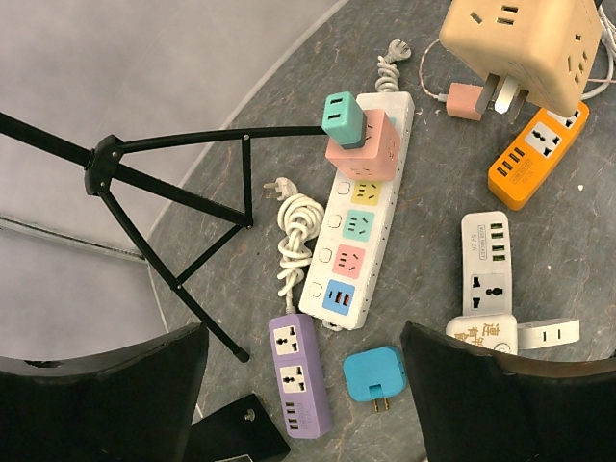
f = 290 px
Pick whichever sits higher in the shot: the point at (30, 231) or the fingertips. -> the point at (30, 231)
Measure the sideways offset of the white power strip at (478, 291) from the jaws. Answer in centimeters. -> 16.1 right
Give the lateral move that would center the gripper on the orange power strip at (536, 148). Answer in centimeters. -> 23.7 right
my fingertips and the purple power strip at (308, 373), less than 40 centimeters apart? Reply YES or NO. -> YES
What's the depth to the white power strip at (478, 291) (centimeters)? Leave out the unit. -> 24.1
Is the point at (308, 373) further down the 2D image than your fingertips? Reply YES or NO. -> YES
